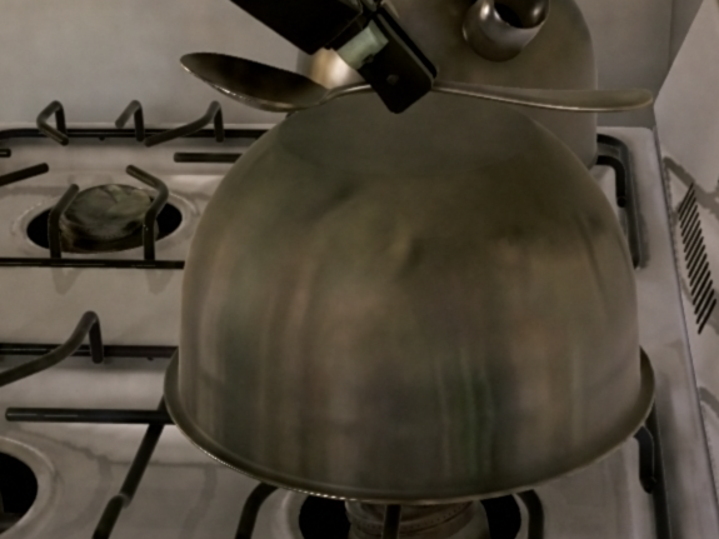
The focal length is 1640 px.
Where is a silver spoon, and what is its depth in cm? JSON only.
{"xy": [286, 94], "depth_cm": 69.3}
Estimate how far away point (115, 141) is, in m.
1.185
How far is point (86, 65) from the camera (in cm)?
128.2
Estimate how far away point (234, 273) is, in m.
0.648
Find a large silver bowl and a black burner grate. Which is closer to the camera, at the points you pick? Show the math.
Large silver bowl: at (379, 343), depth ≈ 61.7 cm
Black burner grate: at (173, 134), depth ≈ 109.4 cm
Comparison: 61.7 < 109.4
Closer to the camera: large silver bowl
